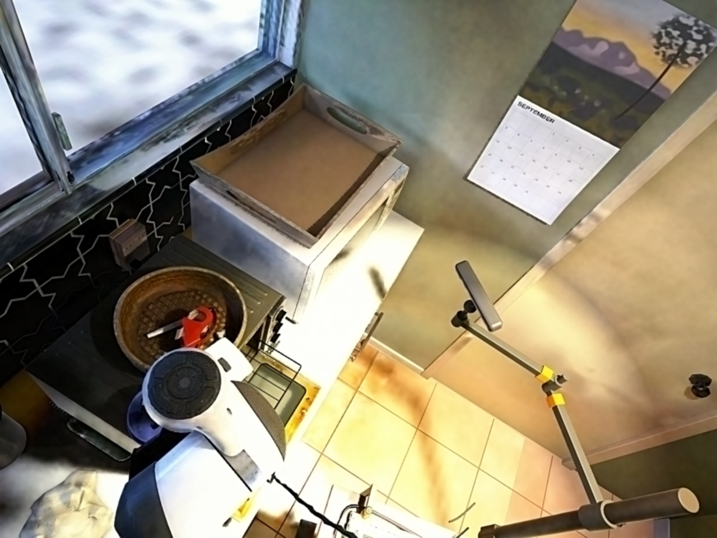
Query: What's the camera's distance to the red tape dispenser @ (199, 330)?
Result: around 0.86m
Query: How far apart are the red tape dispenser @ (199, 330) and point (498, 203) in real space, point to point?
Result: around 1.03m
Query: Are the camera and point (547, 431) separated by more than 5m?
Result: no
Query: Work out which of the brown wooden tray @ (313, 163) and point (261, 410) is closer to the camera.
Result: point (261, 410)
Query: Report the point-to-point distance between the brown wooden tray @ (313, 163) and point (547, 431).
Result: around 1.83m
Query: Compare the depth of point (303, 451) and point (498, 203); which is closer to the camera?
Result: point (498, 203)
